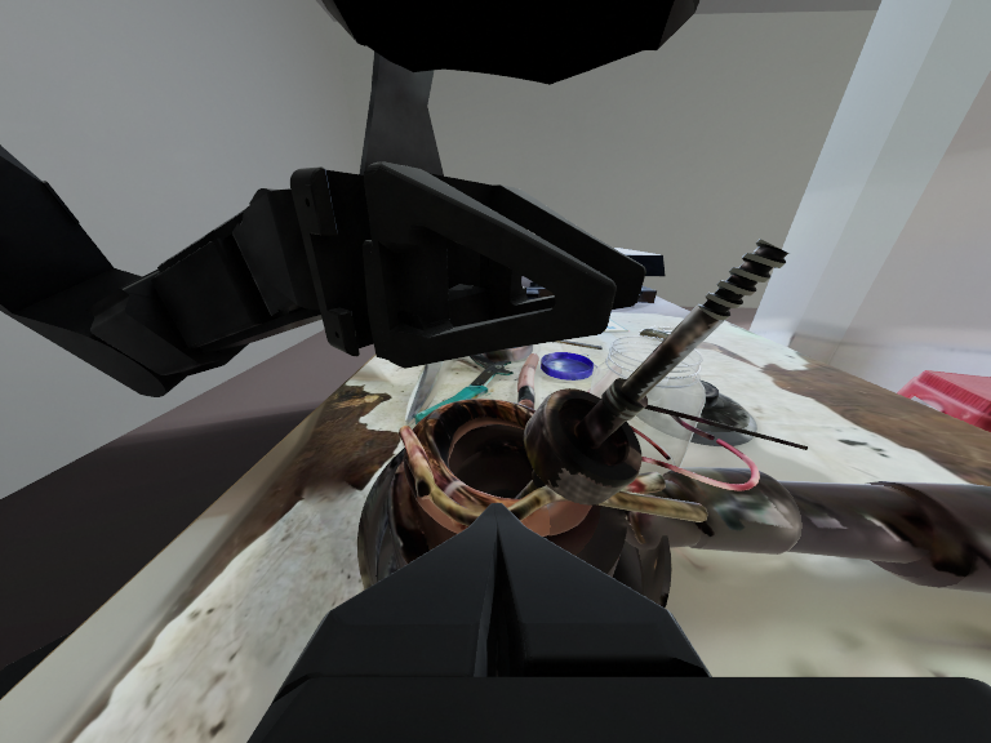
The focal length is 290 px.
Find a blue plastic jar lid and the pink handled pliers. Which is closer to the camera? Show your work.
Blue plastic jar lid: pixel (560, 363), depth ≈ 43.9 cm
Pink handled pliers: pixel (529, 366), depth ≈ 38.7 cm
Compare the depths: 38.7 < 43.9
Answer: pink handled pliers
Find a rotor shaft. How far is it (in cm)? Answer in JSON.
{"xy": [564, 457], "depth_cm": 10.7}
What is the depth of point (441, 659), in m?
0.029
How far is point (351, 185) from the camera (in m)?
0.105
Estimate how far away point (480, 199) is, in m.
0.131
